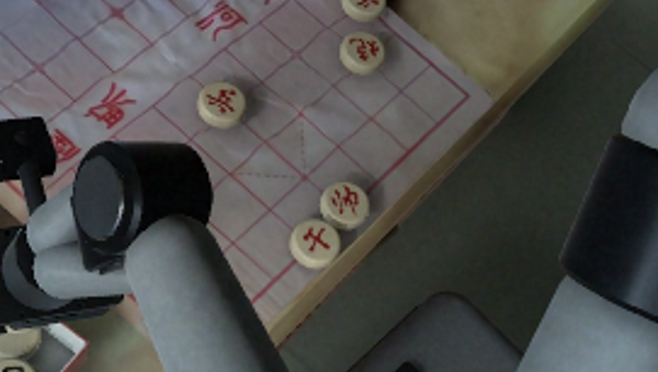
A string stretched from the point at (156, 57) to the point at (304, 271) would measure 25.7 centimeters.
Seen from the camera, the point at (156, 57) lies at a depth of 113.7 centimeters.
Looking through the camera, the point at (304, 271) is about 106.6 centimeters away.
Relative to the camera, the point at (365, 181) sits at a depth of 113.0 centimeters.
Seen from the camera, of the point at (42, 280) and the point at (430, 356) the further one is the point at (430, 356).
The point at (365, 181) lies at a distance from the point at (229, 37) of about 19.9 centimeters.
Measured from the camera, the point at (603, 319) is 47.3 centimeters away.
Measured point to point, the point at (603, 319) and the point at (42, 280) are 39.4 centimeters apart.
